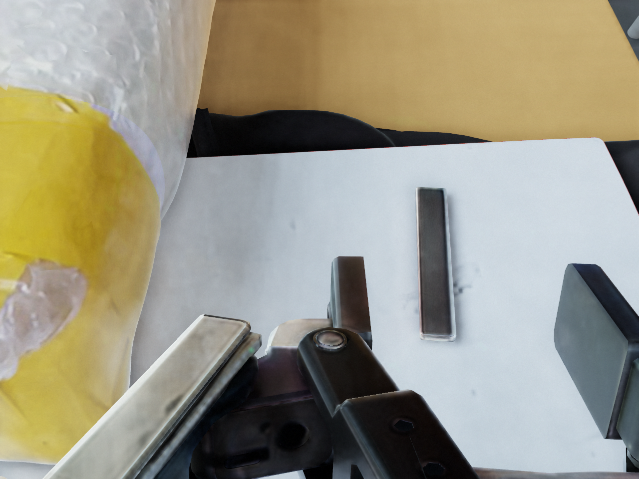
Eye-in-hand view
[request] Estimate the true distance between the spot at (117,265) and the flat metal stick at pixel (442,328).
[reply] 9.5cm
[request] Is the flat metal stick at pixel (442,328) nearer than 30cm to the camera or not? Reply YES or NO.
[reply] YES
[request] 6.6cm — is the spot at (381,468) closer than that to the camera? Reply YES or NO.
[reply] NO
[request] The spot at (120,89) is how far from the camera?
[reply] 20.2cm
